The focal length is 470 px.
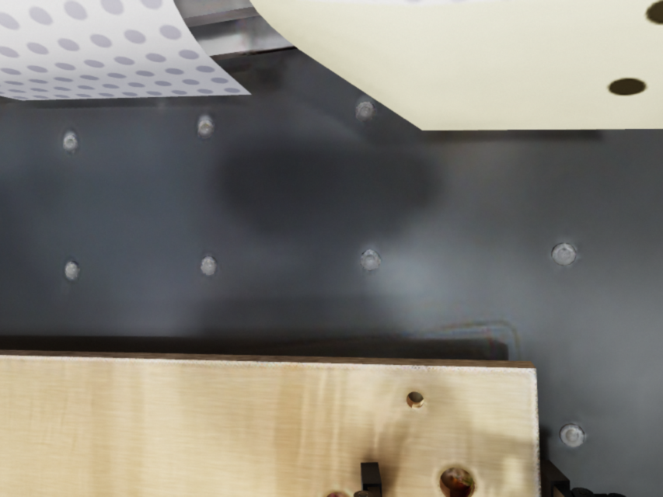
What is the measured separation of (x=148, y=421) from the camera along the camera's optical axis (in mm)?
212

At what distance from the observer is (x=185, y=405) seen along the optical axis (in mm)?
207

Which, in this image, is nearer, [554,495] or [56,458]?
[554,495]

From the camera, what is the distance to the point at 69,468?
22.2cm

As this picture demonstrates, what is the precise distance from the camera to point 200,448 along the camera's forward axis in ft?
0.673

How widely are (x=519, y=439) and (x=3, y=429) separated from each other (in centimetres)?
24.1

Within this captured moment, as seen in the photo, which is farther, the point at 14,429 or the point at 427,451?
the point at 14,429

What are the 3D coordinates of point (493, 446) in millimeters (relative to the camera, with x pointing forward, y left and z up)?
(176, -61, -75)

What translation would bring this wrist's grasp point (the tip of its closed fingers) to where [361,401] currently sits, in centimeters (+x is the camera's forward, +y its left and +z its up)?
(0.4, 3.7, 3.1)

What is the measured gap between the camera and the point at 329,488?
0.626 ft

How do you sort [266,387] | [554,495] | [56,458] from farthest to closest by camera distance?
[56,458]
[266,387]
[554,495]

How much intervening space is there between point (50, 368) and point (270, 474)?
11.9 centimetres

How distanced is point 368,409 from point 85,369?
0.444 ft

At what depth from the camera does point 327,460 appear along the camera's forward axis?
19.1cm

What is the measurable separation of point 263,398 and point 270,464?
1.10 inches

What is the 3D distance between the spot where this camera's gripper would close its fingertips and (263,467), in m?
0.079

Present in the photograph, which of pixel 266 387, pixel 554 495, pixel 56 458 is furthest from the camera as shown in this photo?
pixel 56 458

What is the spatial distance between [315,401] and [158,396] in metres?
0.073

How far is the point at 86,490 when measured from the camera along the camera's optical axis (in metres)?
0.219

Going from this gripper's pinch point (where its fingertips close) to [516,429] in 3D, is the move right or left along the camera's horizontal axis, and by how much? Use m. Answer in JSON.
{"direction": "right", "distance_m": 0.020}

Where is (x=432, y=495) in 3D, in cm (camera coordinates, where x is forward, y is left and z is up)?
(18.1, -3.9, -9.6)

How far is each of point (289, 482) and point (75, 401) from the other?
111mm

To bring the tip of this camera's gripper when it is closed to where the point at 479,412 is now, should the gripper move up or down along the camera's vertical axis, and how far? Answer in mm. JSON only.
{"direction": "up", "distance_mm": 31}

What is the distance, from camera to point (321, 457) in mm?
192

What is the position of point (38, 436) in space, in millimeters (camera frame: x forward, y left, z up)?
(226, 142, -91)

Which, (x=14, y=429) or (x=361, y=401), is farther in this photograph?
(x=14, y=429)

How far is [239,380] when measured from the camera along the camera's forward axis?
0.201m
